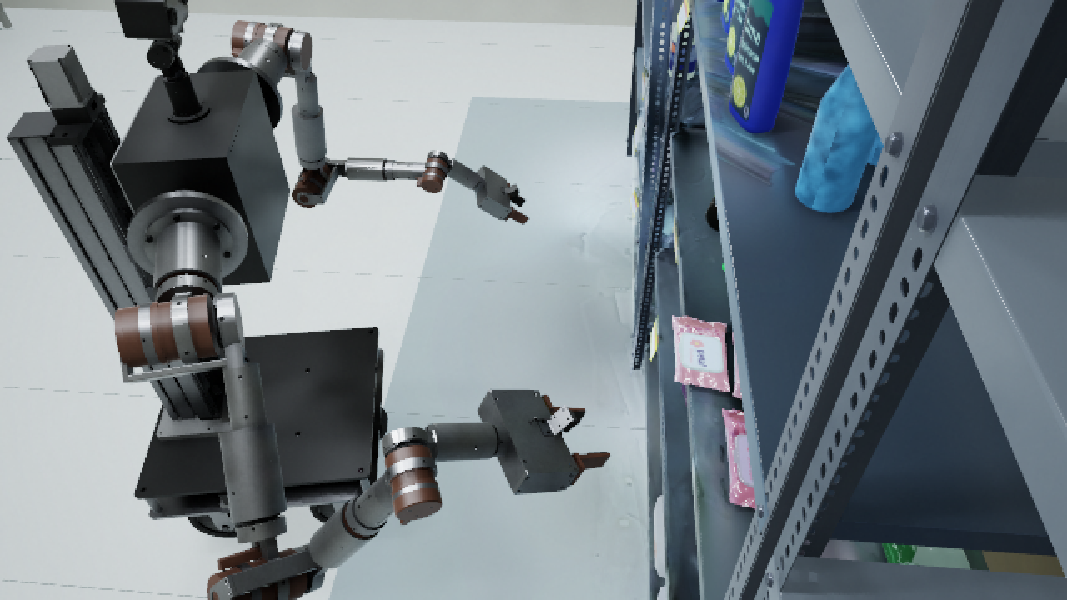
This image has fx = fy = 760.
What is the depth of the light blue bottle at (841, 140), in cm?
87.2
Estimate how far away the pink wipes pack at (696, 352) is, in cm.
127.2
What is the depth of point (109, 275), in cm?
147.8
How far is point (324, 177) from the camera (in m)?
1.911
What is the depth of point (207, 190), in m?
1.242
